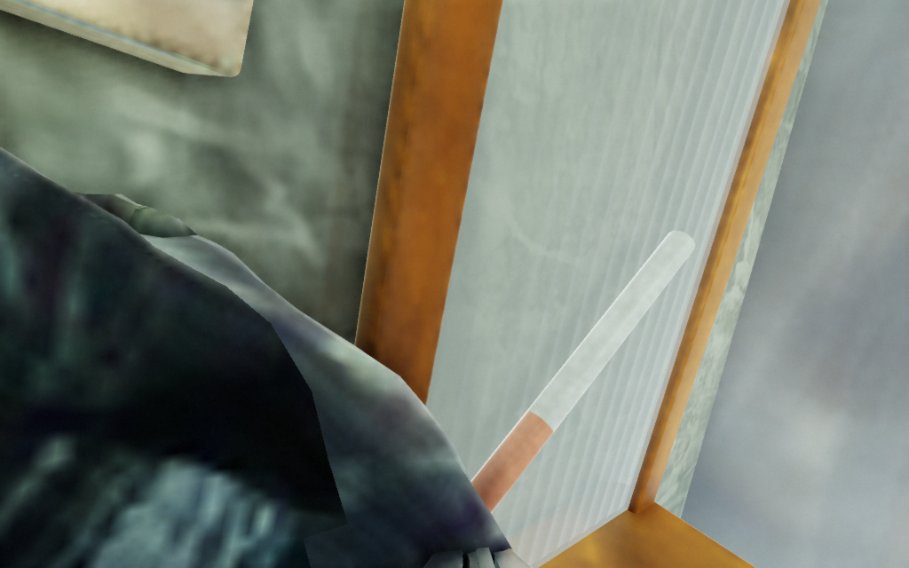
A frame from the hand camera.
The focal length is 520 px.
To reach the spot at x=360, y=35, the hand has to go left.
Measured left/right from the fingertips, the spot at x=59, y=41 sits 0.063 metres to the left.
I need to move sideways to line up with the spot at x=849, y=211, and the move is 0.210 metres to the right.
To be level with the spot at x=360, y=35, the gripper must still advance 0.052 metres.
